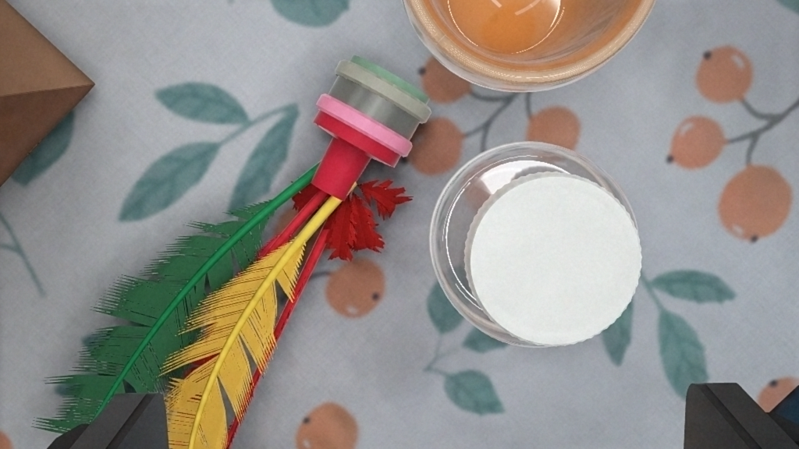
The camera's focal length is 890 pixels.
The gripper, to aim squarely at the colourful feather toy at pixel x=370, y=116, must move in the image up.
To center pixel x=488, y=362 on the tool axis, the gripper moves 29 millimeters to the right and 59 millimeters down.
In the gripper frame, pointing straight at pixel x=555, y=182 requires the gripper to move up.
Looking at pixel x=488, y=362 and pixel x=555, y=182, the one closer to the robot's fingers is pixel x=555, y=182.
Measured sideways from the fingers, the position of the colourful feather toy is 16 millimeters to the left.
